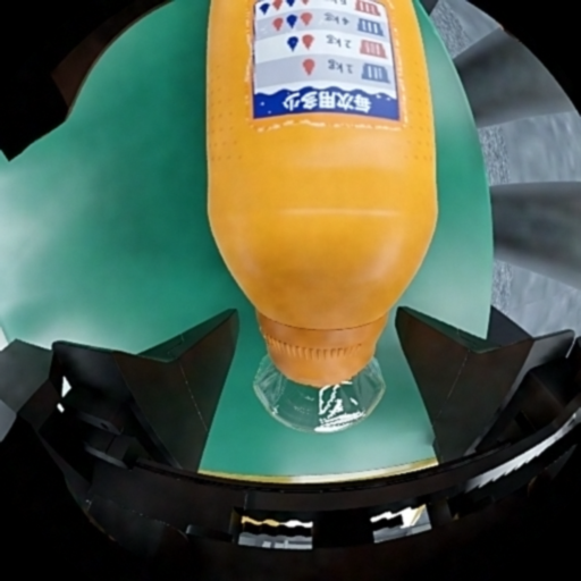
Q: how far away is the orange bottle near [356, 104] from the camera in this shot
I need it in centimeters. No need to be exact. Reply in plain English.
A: Seen from the camera, the orange bottle near [356, 104] lies at a depth of 5cm.
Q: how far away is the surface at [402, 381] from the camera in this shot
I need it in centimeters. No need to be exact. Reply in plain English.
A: Seen from the camera, the surface at [402, 381] lies at a depth of 15cm.
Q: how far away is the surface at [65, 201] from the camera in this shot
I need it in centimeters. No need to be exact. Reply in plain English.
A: Seen from the camera, the surface at [65, 201] lies at a depth of 14cm.
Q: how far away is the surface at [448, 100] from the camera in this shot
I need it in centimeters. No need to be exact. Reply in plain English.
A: Seen from the camera, the surface at [448, 100] lies at a depth of 9cm.
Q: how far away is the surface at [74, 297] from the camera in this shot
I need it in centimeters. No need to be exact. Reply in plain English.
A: Seen from the camera, the surface at [74, 297] lies at a depth of 17cm.
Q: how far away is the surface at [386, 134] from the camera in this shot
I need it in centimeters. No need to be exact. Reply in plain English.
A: Seen from the camera, the surface at [386, 134] lies at a depth of 5cm.
